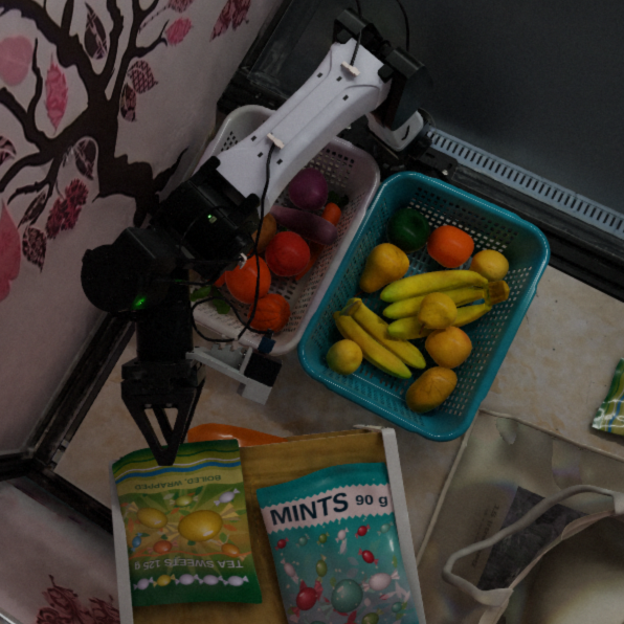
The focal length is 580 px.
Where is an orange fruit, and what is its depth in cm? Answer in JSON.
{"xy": [455, 242], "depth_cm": 89.5}
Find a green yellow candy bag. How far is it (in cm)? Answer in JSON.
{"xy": [207, 553], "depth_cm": 58.1}
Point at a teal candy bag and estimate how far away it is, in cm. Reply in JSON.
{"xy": [340, 531], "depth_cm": 56.5}
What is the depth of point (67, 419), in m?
1.018
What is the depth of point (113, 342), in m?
1.035
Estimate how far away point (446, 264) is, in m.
0.920
